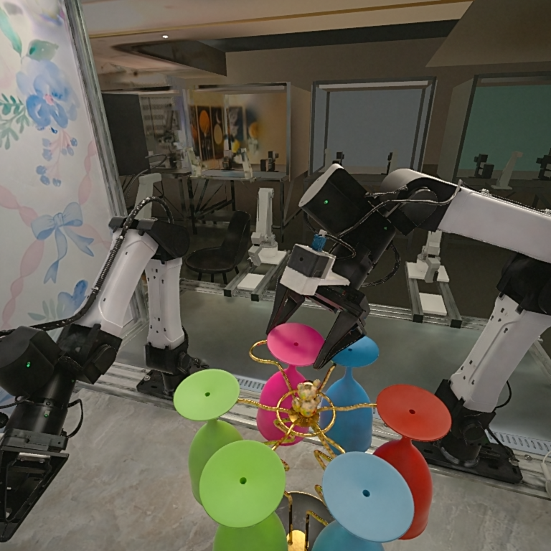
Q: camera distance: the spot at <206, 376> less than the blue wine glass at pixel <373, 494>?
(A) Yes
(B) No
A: B
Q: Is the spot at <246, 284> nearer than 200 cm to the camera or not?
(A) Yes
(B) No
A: A
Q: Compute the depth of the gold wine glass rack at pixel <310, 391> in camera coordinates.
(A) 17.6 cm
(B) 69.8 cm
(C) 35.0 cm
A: C
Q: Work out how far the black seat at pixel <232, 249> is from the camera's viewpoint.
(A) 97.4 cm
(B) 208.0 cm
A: B
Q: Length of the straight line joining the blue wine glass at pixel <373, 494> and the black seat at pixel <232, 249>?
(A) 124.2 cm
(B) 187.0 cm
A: B
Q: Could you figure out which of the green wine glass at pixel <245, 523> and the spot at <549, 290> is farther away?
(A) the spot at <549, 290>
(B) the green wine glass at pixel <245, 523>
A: A
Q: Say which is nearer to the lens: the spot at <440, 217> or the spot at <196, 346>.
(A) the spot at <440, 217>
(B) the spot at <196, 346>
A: A
